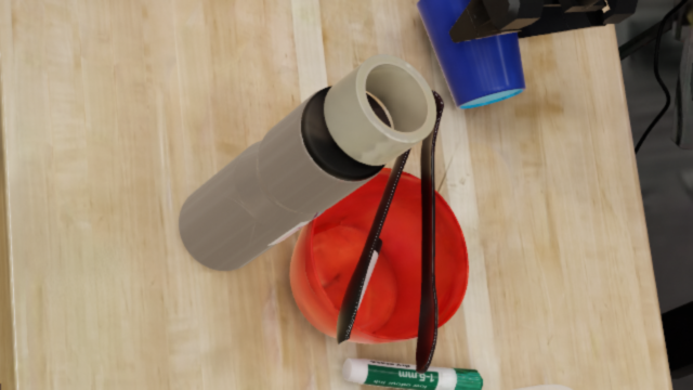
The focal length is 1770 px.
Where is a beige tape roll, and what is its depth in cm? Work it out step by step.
Position in the image: (341, 121)
Edge pixels: (334, 141), (424, 78)
Apparent size = sqrt((424 - 334)**2 + (141 - 78)**2) = 110 px
Real size ~ 7.5 cm
Depth = focal length * real size / apparent size = 1770 * 7.5 / 110 = 120.7 cm
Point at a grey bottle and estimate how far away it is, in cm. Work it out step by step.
Position in the image: (250, 203)
Edge pixels: (239, 153), (297, 229)
Apparent size = sqrt((297 - 239)**2 + (229 - 153)**2) = 96 px
Real size ~ 7.0 cm
Depth = focal length * real size / apparent size = 1770 * 7.0 / 96 = 129.1 cm
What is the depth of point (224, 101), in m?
1.43
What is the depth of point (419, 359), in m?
1.32
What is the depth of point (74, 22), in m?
1.39
